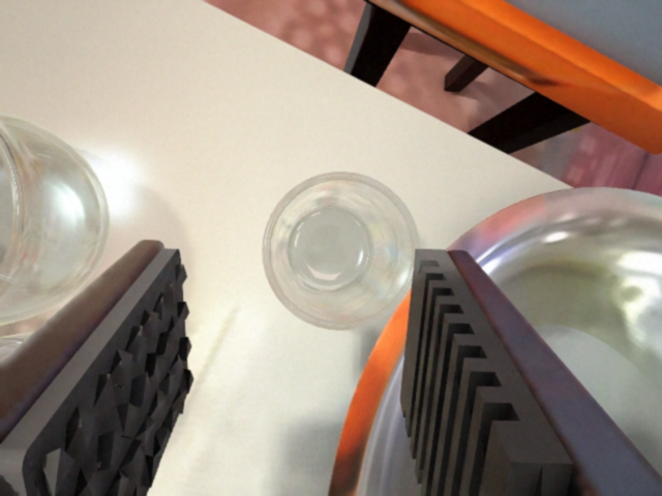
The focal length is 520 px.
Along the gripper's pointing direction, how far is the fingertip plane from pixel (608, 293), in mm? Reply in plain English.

136 mm or so.

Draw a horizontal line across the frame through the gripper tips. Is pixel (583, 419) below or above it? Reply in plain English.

Pixel (583, 419) appears below the gripper tips in the frame.

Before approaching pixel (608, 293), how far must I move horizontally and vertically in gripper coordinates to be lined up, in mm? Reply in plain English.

The in-plane displacement from the gripper axis to pixel (608, 293) amounts to 124 mm to the right and 62 mm down.

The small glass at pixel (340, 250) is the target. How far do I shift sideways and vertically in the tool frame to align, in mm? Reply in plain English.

Move 9 mm to the right and 38 mm down.

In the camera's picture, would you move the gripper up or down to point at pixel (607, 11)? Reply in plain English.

It's up.

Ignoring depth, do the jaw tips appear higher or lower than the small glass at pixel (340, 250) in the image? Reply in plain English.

In the image, the jaw tips appear lower than the small glass at pixel (340, 250).

